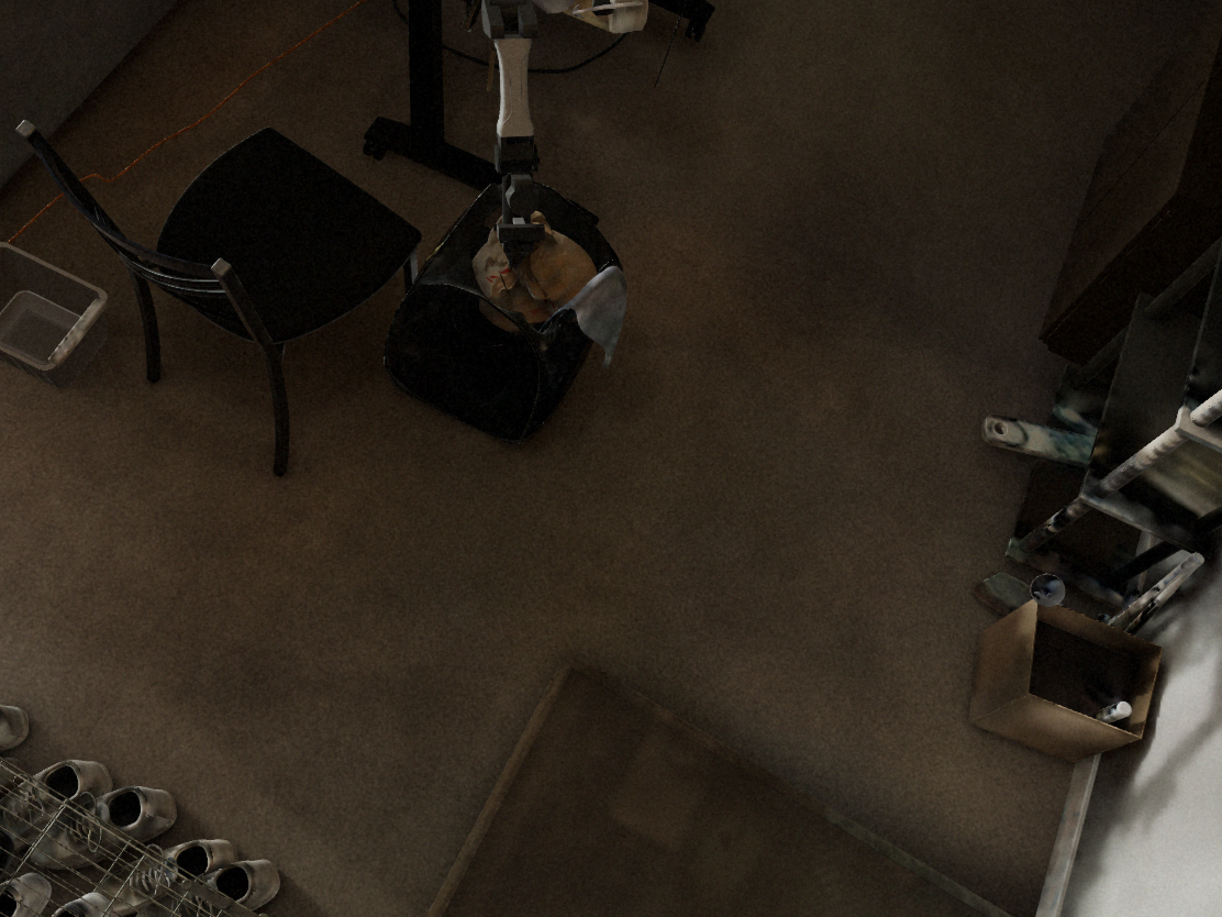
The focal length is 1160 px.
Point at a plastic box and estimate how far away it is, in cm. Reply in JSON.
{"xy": [23, 330], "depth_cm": 279.9}
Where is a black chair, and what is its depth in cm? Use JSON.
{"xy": [251, 235], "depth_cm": 244.5}
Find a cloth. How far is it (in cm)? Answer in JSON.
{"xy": [600, 310], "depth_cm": 240.4}
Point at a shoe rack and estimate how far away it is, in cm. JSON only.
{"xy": [223, 905], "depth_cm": 176.3}
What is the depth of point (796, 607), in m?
2.77
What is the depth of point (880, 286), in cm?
319.8
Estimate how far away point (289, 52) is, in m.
3.25
